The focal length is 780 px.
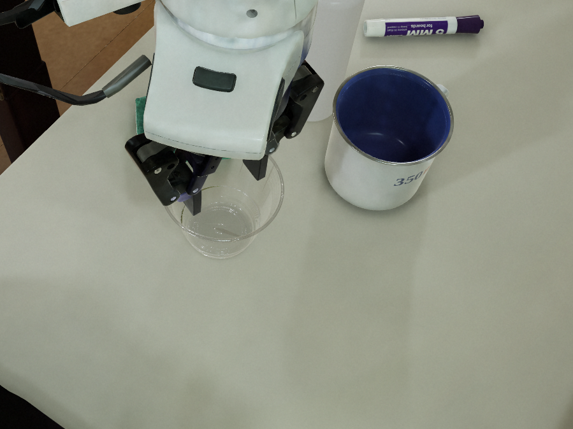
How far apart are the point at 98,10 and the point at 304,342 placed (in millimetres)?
307

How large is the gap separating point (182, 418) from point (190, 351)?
5.2 centimetres

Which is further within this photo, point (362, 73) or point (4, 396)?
point (362, 73)

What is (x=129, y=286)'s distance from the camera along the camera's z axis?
2.074ft

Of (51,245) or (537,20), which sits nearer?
(51,245)

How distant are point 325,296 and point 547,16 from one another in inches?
16.00

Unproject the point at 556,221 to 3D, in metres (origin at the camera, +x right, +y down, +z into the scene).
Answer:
(0.241, 0.006, 0.704)

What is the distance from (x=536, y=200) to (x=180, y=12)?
1.448 ft

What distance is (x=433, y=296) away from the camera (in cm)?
65.6

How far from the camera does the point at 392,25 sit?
77.4 cm

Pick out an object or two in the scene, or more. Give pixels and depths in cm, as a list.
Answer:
- white mug (382,133): 72.4 cm

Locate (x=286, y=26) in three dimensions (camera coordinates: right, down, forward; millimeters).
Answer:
(0, -93, 387)

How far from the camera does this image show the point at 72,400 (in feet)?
1.917

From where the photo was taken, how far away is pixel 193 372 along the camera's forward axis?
0.604 metres

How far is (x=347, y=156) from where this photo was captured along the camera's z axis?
63.5cm

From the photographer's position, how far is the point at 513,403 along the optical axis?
61.9cm

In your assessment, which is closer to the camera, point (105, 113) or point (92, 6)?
point (92, 6)

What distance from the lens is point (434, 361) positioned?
62.9cm
